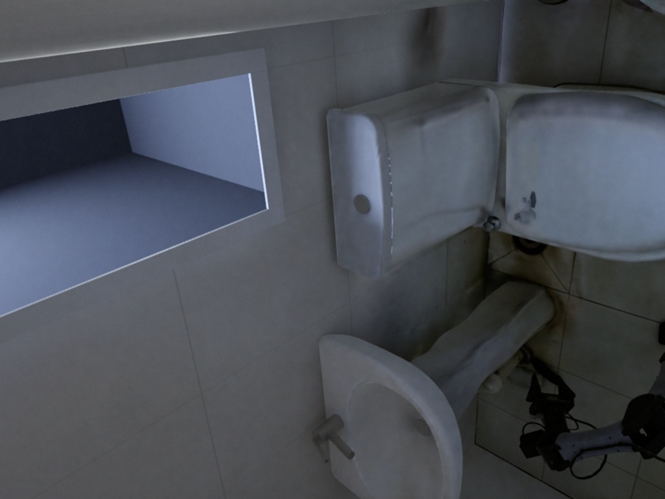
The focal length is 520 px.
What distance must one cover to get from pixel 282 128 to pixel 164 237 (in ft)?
4.585

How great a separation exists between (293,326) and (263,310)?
0.114 meters

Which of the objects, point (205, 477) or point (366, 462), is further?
point (366, 462)

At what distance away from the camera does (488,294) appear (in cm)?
191.7

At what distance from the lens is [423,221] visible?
3.855ft

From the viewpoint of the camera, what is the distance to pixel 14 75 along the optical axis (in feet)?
2.291

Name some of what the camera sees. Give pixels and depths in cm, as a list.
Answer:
- toilet tank lid [363, 186]: 107.9 cm
- white pedestal sink [372, 407]: 135.3 cm
- white toilet lid [567, 166]: 109.8 cm

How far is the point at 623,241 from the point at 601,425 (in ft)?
3.211

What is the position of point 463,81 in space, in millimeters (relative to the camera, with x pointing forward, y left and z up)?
(1275, -318, 408)

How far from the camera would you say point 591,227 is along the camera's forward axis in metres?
1.115

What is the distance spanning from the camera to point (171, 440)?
1053 millimetres

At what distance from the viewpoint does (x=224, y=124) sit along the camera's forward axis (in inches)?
108.55

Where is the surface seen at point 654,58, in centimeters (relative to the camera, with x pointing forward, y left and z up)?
(129.3, -79.5, 47.2)

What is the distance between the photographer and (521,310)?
165.0 centimetres

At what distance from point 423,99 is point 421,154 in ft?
0.460

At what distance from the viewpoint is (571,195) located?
1.115 m

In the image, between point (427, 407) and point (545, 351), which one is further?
point (545, 351)

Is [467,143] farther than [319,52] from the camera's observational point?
Yes
